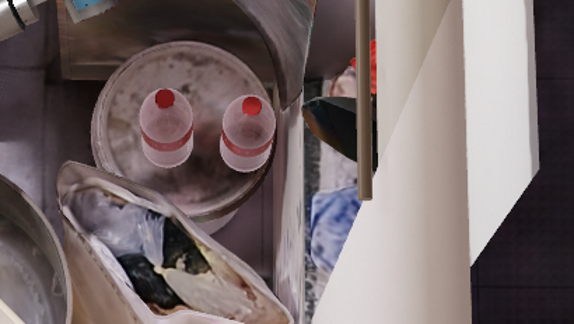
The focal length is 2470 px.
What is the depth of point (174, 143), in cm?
410.4
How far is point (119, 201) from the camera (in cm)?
394.9
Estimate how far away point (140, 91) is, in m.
4.316
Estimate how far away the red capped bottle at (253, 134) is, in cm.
413.2
